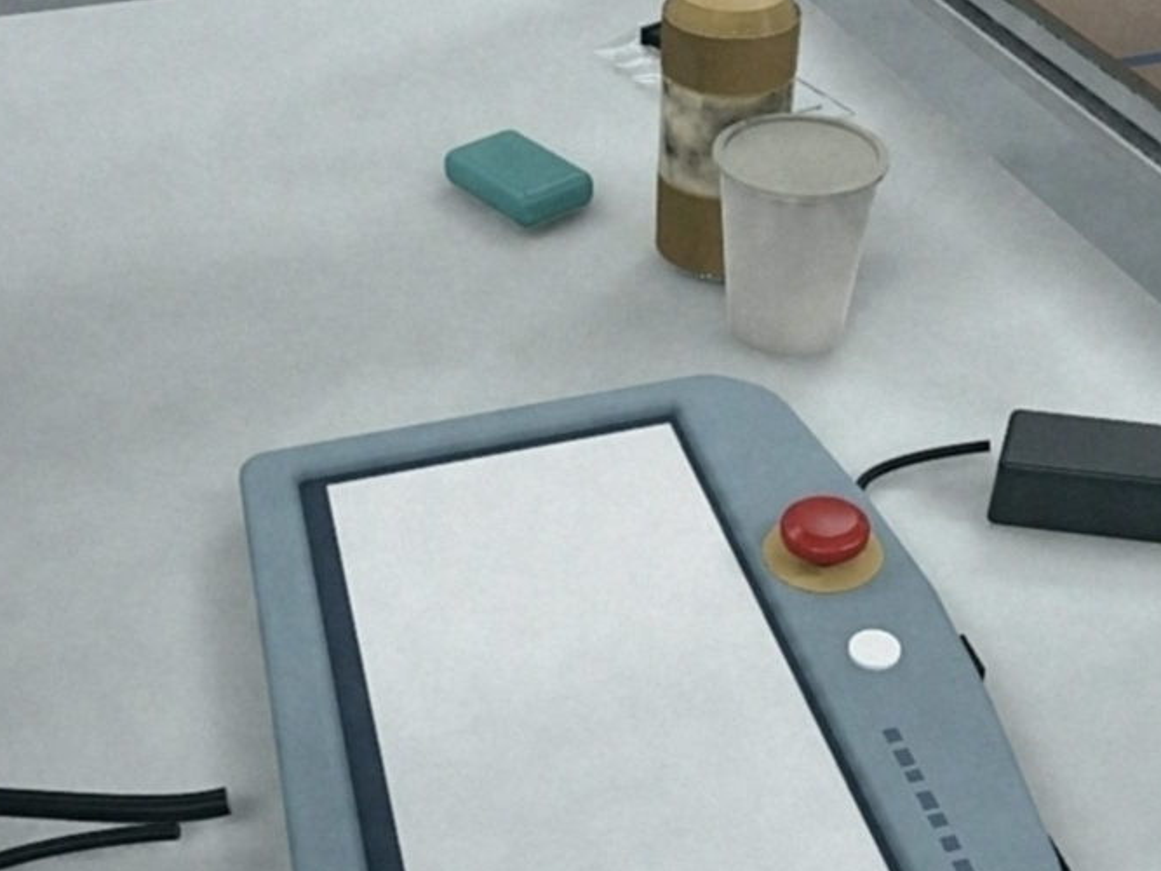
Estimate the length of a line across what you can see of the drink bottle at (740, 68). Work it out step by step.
Actual span ≈ 6.2 cm
Edges: (660, 66), (797, 71)
Span in the image = √((797 - 660)² + (71 - 66)²) = 137 px
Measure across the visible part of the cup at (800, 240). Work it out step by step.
Actual span ≈ 10.8 cm
Edges: (800, 113), (800, 354)
Span in the image = 354 - 113 = 241 px
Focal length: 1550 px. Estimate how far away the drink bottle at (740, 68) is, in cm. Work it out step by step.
Distance from the camera = focal length · actual span / span in the image = 1550 · 6.2 / 137 = 70.1 cm
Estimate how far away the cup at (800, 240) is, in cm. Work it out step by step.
Distance from the camera = focal length · actual span / span in the image = 1550 · 10.8 / 241 = 69.5 cm
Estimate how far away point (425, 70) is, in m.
0.94
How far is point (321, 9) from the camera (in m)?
1.01
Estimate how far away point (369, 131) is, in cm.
88.0
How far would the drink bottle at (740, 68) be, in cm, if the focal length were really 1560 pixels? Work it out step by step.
Distance from the camera = focal length · actual span / span in the image = 1560 · 6.2 / 137 = 70.6 cm
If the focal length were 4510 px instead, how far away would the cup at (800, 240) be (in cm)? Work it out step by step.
Distance from the camera = focal length · actual span / span in the image = 4510 · 10.8 / 241 = 202.1 cm
